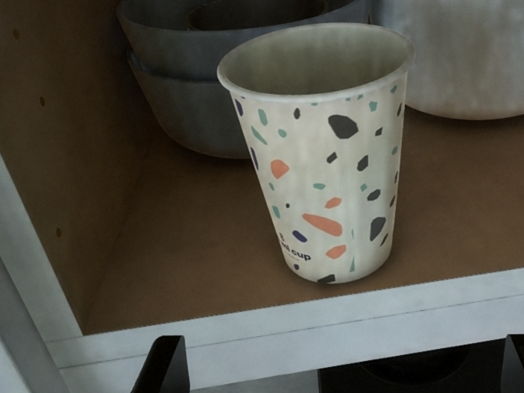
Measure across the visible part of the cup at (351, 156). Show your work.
True size ≈ 12.7 cm
Edges: (302, 25), (388, 256)
Apparent size = sqrt((388 - 302)^2 + (256 - 25)^2) = 246 px
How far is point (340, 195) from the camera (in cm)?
25.2
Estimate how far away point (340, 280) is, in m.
0.29
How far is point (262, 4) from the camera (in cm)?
46.5
